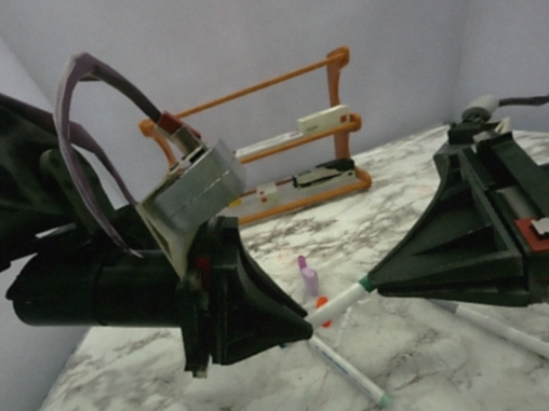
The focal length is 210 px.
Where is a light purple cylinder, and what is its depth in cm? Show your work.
Pixel: (308, 278)
Opposite edges: (307, 267), (314, 296)
Apparent size = sqrt((314 - 307)**2 + (296 - 267)**2) = 30 px
True size ~ 4.7 cm
Depth = focal length * true size / apparent size = 210 * 4.7 / 30 = 32.9 cm
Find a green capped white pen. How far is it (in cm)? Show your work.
Pixel: (321, 318)
Opposite edges: (310, 323), (362, 287)
Apparent size = sqrt((362 - 310)**2 + (323 - 287)**2) = 63 px
True size ~ 5.5 cm
Depth = focal length * true size / apparent size = 210 * 5.5 / 63 = 18.3 cm
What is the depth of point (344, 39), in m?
0.602
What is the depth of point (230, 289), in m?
0.149
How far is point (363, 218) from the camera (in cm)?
44.4
